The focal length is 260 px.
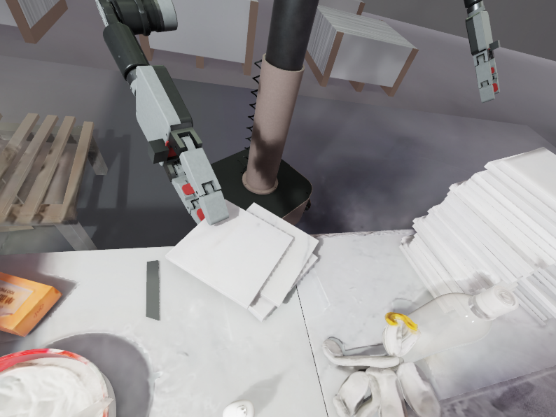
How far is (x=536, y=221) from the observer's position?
0.32 metres

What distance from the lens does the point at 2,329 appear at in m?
0.33

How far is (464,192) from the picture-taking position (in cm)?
38.7

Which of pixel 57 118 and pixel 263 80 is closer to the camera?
pixel 263 80

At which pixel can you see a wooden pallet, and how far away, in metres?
(49, 214), 1.011 metres

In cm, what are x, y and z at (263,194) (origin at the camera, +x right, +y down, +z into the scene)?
(-7.0, -6.2, 134.5)

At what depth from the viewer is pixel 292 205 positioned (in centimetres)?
133.6

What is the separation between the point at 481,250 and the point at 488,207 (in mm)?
72

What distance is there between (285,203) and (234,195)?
25.9 centimetres

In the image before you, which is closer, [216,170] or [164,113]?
[164,113]

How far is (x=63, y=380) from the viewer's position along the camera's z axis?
292 millimetres

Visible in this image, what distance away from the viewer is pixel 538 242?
318mm

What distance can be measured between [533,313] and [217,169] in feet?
4.26

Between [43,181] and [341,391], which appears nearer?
[341,391]

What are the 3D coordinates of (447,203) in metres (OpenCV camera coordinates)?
(0.283, -0.005, 0.423)

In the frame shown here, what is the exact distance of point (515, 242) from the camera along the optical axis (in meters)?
0.34

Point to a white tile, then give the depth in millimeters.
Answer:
(233, 252), 427 millimeters

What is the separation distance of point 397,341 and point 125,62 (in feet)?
2.02

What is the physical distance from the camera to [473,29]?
835 millimetres
